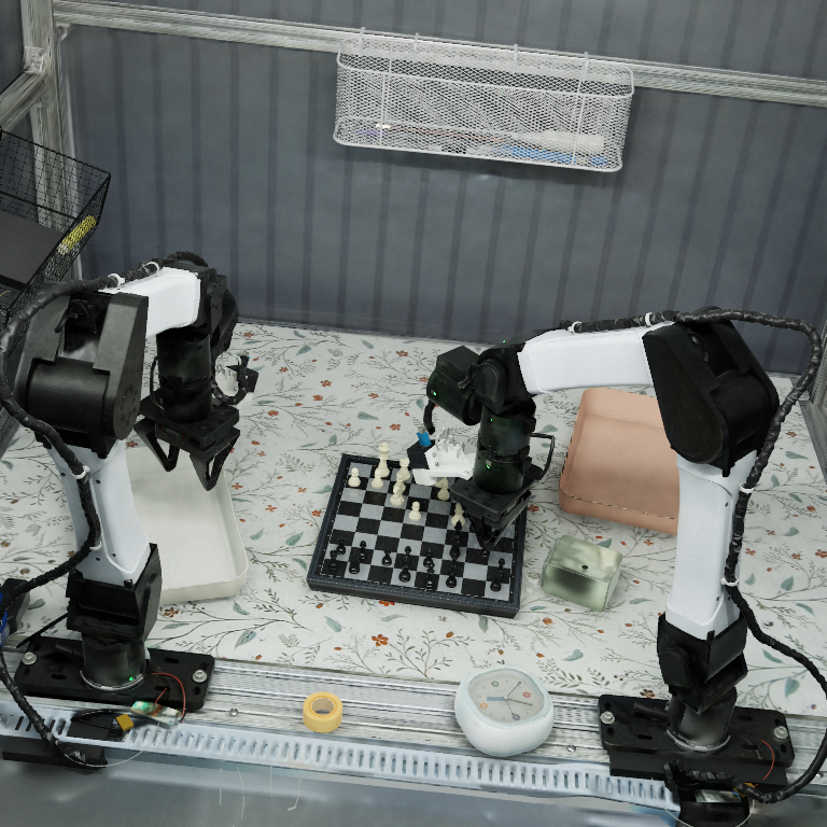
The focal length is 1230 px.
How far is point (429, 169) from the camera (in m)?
1.809
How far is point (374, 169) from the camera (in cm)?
181.6
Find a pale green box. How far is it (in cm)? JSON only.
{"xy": [573, 579], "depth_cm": 143.4}
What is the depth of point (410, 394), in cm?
179.5
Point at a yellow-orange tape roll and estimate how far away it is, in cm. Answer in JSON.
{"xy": [311, 702], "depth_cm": 127.4}
